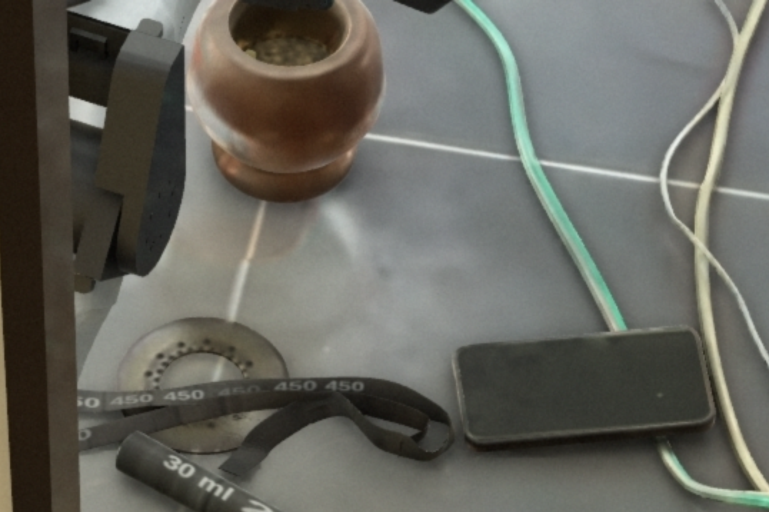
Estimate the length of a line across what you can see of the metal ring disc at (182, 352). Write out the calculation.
True size ≈ 8.8 cm
Edge pixels: (121, 358), (272, 344)
Apparent size = √((272 - 121)² + (358 - 344)²) = 152 px
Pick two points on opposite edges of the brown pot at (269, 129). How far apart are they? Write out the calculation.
True size ≈ 11.5 cm
Edge pixels: (190, 101), (384, 101)
Apparent size = 384 - 190 = 194 px
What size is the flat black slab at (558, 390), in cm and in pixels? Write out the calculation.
True size ≈ 14.5 cm
Edge pixels: (457, 400), (708, 377)
Apparent size = √((708 - 457)² + (400 - 377)²) = 252 px
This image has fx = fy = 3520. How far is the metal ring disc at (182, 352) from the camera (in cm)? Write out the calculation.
Distance from the camera = focal length · true size / apparent size = 3520 · 8.8 / 152 = 203.8 cm
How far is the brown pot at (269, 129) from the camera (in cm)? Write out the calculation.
Distance from the camera = focal length · true size / apparent size = 3520 · 11.5 / 194 = 208.7 cm
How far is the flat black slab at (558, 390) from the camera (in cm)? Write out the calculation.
Distance from the camera = focal length · true size / apparent size = 3520 · 14.5 / 252 = 202.5 cm
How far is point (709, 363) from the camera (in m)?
2.037
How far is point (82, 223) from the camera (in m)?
1.680
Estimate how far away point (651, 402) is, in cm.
200.6
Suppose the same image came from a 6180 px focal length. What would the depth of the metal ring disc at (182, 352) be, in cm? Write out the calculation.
Distance from the camera = focal length · true size / apparent size = 6180 · 8.8 / 152 = 357.8 cm
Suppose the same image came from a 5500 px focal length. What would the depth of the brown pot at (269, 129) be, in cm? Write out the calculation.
Distance from the camera = focal length · true size / apparent size = 5500 · 11.5 / 194 = 326.0 cm
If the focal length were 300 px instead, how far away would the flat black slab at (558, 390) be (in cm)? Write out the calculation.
Distance from the camera = focal length · true size / apparent size = 300 · 14.5 / 252 = 17.3 cm
